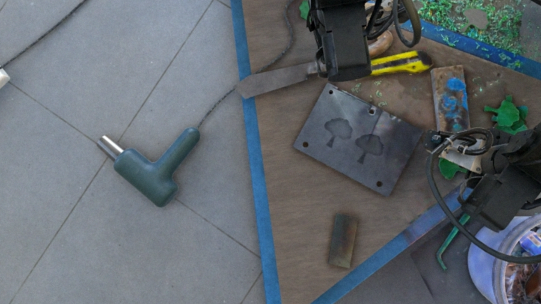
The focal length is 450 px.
How far apart are point (430,221) and the yellow utility knife near (418,60) in real space, point to point? Answer in a sentence.
It comes to 0.304 m.
Okay, how far behind point (510,134) does the wooden block near (454,112) sit? Answer in a sentence.
It's 0.133 m farther away.
what depth is the yellow utility knife near (418,60) at
Answer in a sentence.
The yellow utility knife near (418,60) sits about 0.854 m away.
Which is the far one, point (505,158) or point (372,221)? Answer in a sentence.
Point (372,221) is the more distant one.
What's the camera depth reading for the grey metal mould plate near (388,145)? Tell me briefly.
Close to 0.842 m.
How far does the camera sit from the heat gun near (128,161)? Answer in a sentence.
The heat gun near (128,161) sits about 0.888 m away.
